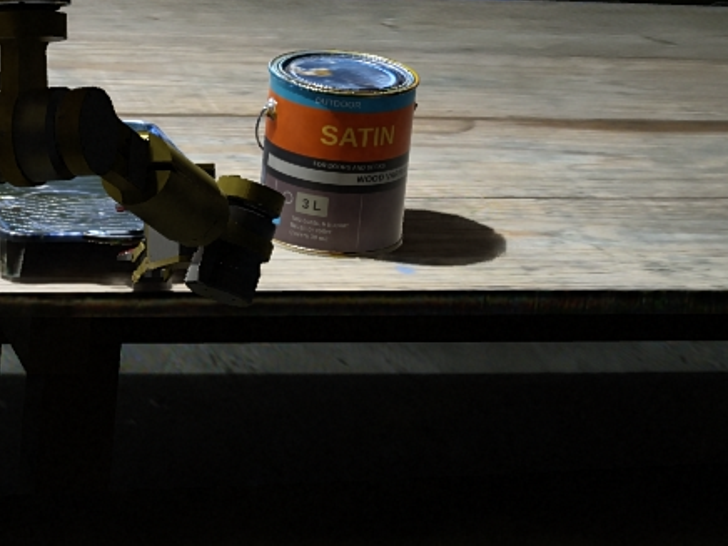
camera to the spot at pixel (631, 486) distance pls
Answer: 14.5 feet
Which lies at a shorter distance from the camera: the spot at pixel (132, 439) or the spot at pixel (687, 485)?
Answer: the spot at pixel (687, 485)
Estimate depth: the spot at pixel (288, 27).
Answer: 16.3 feet
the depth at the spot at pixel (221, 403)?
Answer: 19.0 feet
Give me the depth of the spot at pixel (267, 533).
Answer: 13.8 feet
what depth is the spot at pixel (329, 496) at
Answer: 14.1 feet
